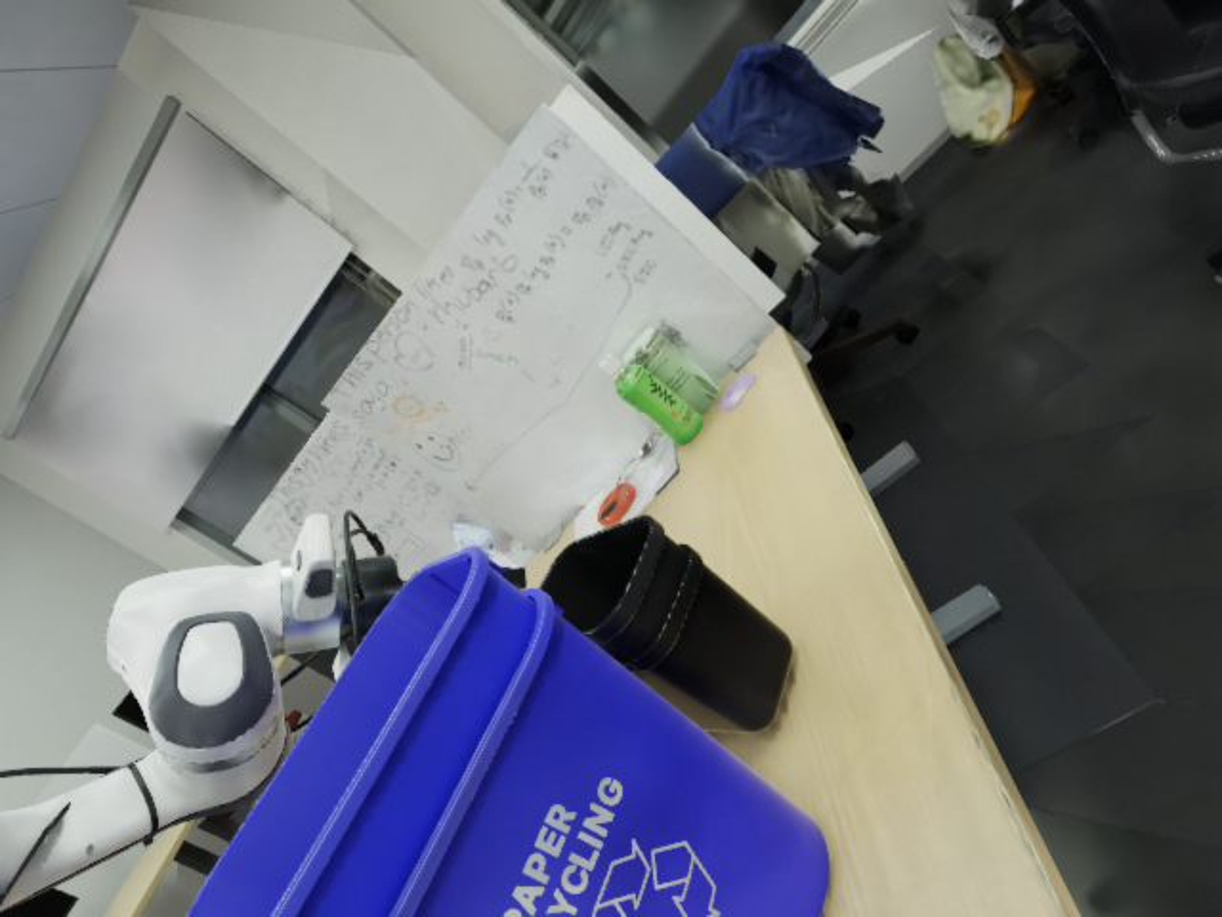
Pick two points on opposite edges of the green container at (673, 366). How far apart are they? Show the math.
Real span ≈ 17.9 cm
Edge pixels: (634, 340), (717, 396)
Apparent span = √((717 - 634)² + (396 - 340)²) = 100 px
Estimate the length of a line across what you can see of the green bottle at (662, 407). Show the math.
Real span ≈ 21.0 cm
Edge pixels: (603, 358), (696, 436)
Apparent span = √((696 - 603)² + (436 - 358)²) = 121 px
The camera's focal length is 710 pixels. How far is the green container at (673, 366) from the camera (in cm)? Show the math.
Distance = focal length · real span / apparent span = 710 · 17.9 / 100 = 127.1 cm
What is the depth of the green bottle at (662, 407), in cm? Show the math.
Distance = focal length · real span / apparent span = 710 · 21.0 / 121 = 123.2 cm
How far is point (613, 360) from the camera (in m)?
1.202
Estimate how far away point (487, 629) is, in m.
0.422
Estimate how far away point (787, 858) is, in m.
0.508
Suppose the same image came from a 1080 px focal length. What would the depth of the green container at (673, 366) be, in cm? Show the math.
Distance = focal length · real span / apparent span = 1080 · 17.9 / 100 = 193.3 cm
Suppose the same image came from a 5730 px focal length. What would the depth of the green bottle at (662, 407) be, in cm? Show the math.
Distance = focal length · real span / apparent span = 5730 · 21.0 / 121 = 994.5 cm
